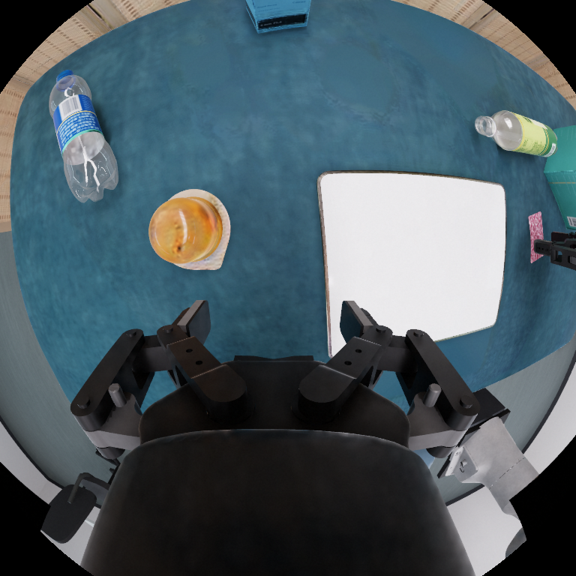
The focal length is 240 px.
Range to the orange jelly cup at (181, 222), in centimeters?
18.6 centimeters or so.
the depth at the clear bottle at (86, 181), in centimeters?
I'd say 16.5 centimeters.
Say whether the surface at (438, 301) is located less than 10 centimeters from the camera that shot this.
no
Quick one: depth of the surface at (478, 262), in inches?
Somewhere near 10.1 inches.
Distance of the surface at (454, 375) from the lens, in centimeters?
Its depth is about 7.1 centimeters.
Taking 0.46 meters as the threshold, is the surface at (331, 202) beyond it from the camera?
no
